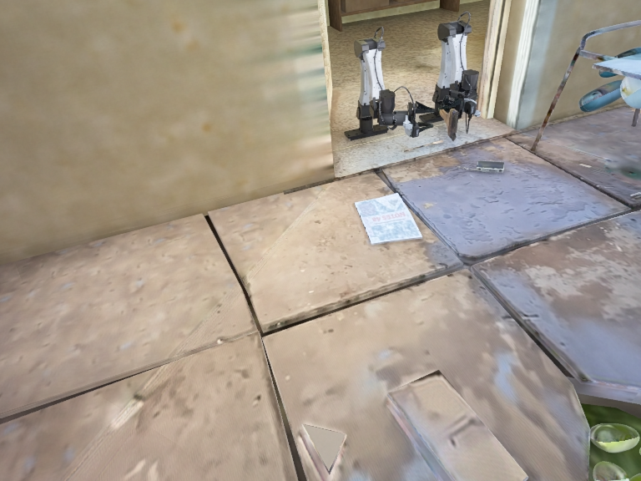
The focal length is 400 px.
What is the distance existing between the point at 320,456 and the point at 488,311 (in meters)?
0.537

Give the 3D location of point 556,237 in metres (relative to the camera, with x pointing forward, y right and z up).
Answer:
(1.176, 0.694, 0.009)

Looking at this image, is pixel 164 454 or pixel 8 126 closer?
pixel 164 454

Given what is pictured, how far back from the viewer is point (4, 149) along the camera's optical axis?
118.2 cm

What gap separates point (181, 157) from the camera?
1356 millimetres

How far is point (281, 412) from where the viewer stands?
0.861 m

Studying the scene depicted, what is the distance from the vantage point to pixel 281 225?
138.3 cm

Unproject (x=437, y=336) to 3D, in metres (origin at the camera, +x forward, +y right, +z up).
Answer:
(0.956, 0.281, -0.229)

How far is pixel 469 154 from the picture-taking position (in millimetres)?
1633

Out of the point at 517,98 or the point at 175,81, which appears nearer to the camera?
the point at 175,81

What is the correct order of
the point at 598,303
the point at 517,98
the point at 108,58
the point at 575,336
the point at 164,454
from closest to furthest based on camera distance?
the point at 164,454 → the point at 575,336 → the point at 598,303 → the point at 108,58 → the point at 517,98

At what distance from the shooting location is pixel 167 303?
1.139m

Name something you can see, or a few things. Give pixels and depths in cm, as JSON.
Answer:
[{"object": "booklet", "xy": [390, 213], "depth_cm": 135.8}, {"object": "wide wooden brush", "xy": [451, 118], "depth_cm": 143.8}, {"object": "metal chair", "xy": [626, 68], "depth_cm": 116.7}]

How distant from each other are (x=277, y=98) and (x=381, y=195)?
1.632ft

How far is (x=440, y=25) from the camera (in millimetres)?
1651

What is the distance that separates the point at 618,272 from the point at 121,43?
4.880 feet

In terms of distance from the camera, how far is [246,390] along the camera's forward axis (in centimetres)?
89.4

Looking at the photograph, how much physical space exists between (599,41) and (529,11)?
364 millimetres
